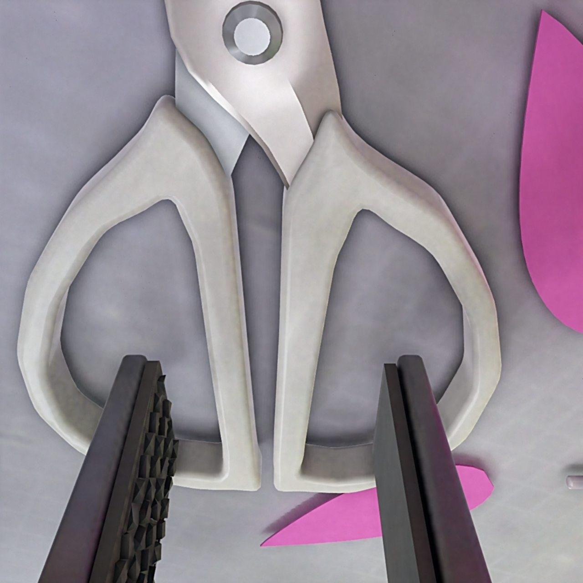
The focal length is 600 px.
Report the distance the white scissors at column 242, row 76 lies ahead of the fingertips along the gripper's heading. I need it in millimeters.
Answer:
Approx. 7 millimeters
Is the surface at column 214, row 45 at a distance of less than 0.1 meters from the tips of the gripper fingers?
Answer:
Yes
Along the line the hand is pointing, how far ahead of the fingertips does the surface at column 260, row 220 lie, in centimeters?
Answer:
Approx. 1.6 centimeters
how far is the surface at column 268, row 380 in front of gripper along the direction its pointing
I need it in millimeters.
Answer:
Approx. 16 millimeters
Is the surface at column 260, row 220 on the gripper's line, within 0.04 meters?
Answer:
Yes
